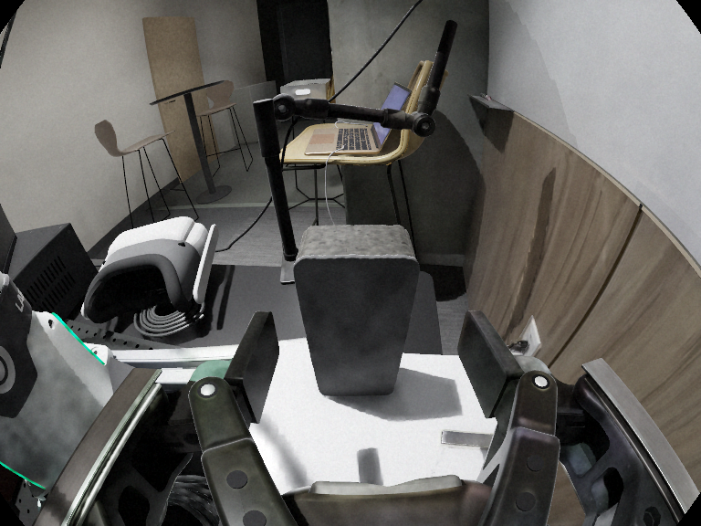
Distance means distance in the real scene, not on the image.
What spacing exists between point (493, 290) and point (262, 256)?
1302 mm

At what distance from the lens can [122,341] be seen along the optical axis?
285 millimetres

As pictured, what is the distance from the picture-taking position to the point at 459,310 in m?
1.268

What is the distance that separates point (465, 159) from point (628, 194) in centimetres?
95.3

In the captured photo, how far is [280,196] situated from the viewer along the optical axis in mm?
341

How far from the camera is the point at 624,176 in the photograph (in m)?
0.263

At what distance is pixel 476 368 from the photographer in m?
0.092

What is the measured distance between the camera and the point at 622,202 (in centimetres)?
27.7

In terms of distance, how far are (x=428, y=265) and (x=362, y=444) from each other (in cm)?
143.2

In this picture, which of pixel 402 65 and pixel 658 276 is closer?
pixel 658 276

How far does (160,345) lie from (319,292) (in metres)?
0.282

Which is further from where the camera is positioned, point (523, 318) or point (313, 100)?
point (523, 318)

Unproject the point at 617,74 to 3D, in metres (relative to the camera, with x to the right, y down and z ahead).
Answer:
(0.391, -0.276, 0.224)

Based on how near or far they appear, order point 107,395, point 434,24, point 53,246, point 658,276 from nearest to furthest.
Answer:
point 107,395 < point 658,276 < point 53,246 < point 434,24

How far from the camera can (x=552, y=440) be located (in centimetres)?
4.1

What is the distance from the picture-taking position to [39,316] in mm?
132

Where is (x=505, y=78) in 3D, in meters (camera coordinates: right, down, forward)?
(0.504, -0.600, 0.712)
